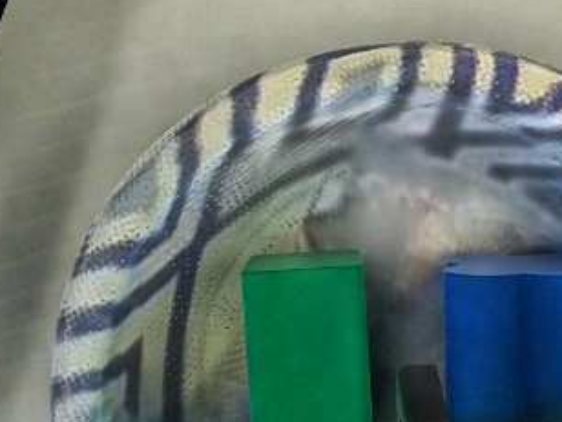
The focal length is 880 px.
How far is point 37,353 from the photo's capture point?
227 millimetres

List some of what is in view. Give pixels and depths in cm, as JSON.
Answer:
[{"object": "blue clover block", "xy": [544, 366], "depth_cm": 18.4}]

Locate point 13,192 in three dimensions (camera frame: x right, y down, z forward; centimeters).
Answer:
(-6.4, -0.4, 22.3)

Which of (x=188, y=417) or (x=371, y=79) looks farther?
(x=188, y=417)

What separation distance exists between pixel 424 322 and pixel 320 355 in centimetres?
3.7

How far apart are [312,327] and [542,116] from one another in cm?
6.6

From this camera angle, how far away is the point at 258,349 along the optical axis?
192mm

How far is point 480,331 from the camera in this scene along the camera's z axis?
0.186m

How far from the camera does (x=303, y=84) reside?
177 millimetres

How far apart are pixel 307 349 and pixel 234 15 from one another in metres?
0.082

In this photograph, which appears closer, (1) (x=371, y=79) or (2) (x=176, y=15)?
(1) (x=371, y=79)

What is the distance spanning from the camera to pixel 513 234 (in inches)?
8.34

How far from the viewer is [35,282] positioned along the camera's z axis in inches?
8.86

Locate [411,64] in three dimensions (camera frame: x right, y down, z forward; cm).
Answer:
(2.6, -2.9, 17.5)

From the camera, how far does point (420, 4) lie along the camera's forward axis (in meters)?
0.210

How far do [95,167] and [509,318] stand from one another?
0.346ft

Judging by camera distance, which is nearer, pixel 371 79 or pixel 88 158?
pixel 371 79

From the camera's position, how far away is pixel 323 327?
0.191 meters
